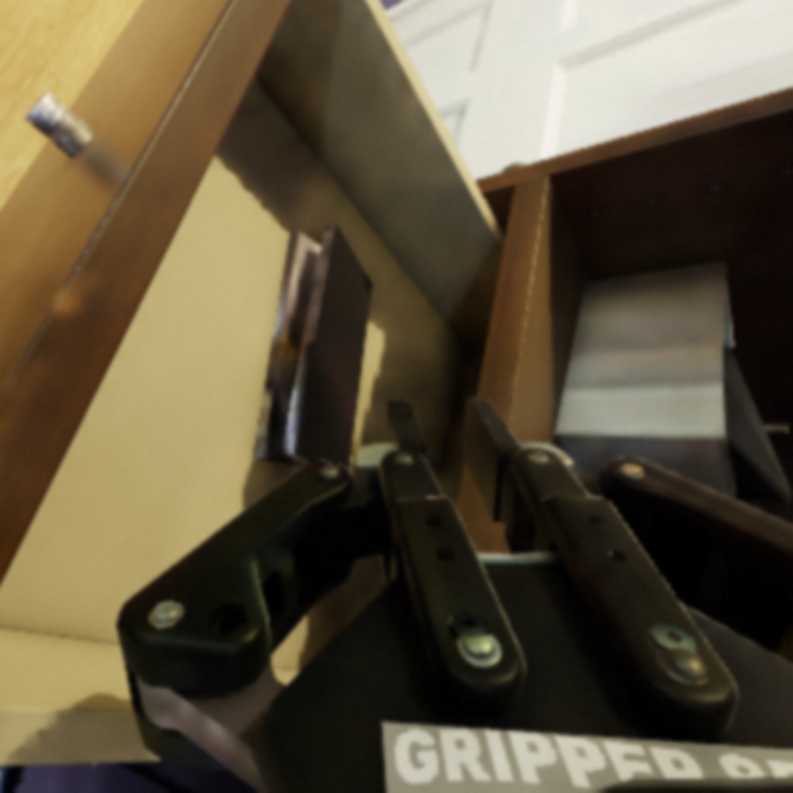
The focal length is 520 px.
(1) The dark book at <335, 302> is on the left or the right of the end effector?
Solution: Left.
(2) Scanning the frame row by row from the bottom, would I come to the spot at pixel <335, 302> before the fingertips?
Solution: No.
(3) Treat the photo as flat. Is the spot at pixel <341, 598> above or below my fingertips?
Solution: Below.
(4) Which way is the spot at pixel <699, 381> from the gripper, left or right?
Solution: Right.
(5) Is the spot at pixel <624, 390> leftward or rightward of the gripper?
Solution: Right.
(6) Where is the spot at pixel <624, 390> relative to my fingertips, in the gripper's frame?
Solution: 13.7 cm right, 4.1 cm down and 13.9 cm forward.
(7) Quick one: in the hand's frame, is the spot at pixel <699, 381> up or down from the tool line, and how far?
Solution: 2.9 cm down.
